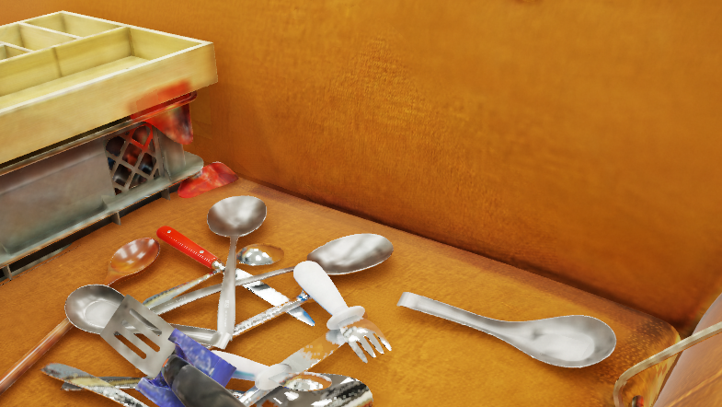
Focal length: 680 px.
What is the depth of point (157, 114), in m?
0.709
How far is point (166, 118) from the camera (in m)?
0.723
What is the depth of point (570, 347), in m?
0.495
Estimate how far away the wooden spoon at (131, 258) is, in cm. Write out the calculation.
True size ≈ 5.8 cm
Opposite edges: (107, 271), (159, 245)
Size in the image = √((159 - 107)² + (271 - 245)²) = 58 px
Distance from the camera = focal length × true size / size in the image = 680 × 5.8 / 58 = 68.0 cm
